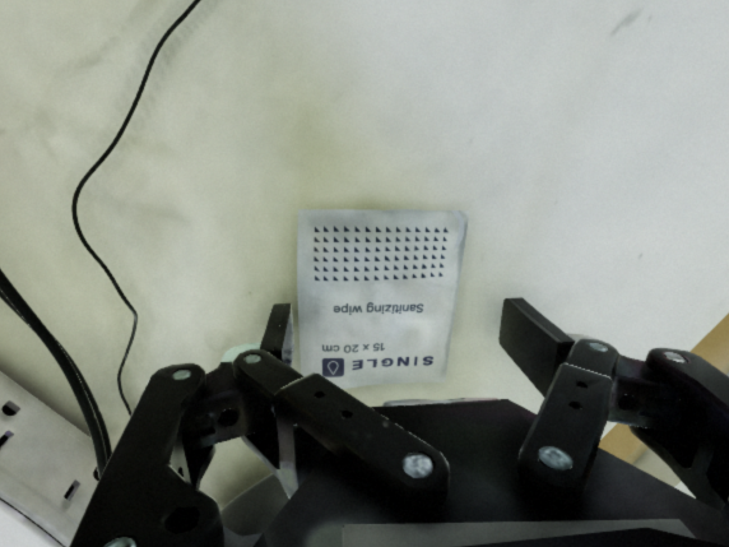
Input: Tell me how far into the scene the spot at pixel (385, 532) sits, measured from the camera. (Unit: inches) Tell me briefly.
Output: Depth: 2.5 inches.
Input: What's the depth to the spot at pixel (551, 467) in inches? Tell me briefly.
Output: 2.9 inches.
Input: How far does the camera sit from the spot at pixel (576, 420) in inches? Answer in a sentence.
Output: I'd say 3.3 inches.
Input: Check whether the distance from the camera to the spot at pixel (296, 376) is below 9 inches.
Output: Yep
